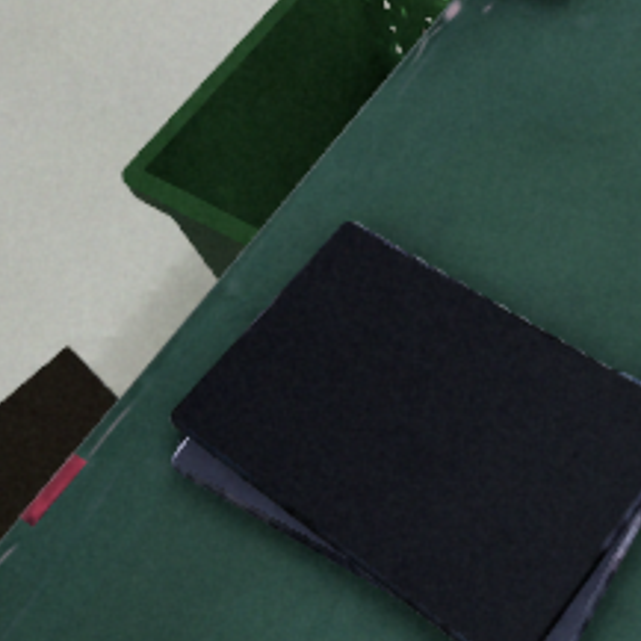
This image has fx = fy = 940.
Out of the spot at x=81, y=370 and the spot at x=202, y=364, closest to the camera is the spot at x=202, y=364.
Judging by eye, the spot at x=326, y=36 is 117 centimeters from the camera.
Of the spot at x=217, y=202 and the spot at x=193, y=488, the one in front from the camera's view is the spot at x=193, y=488.
distance from the spot at x=81, y=370 to the spot at x=217, y=202 is roughly 28 centimeters
